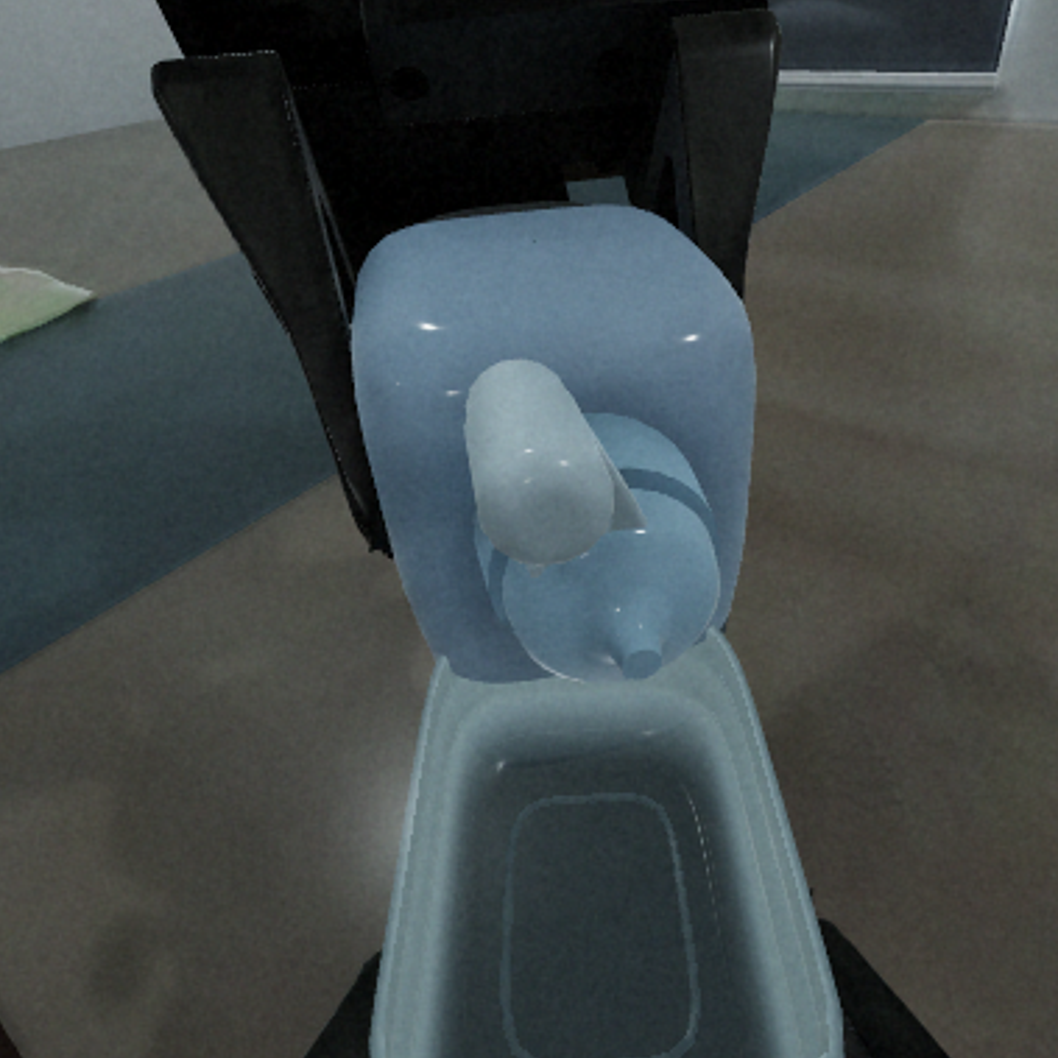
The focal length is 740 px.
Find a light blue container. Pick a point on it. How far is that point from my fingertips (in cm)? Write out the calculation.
Where the fingertips would meet: pixel (603, 968), depth ≈ 9.2 cm
Light blue container: pixel (615, 411), depth ≈ 9.2 cm
Ahead = object depth − fingertip depth = 9.2 − 9.2 = 0.0 cm
Right of the fingertips ≈ 0.2 cm
Down from the fingertips ≈ -6.9 cm
Total distance = √(ahead² + right² + down²) = √(0.0² + 0.2² + (-6.9)²) = 6.9 cm
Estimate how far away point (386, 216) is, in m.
0.159
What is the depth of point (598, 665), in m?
0.085
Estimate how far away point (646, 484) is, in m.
0.084
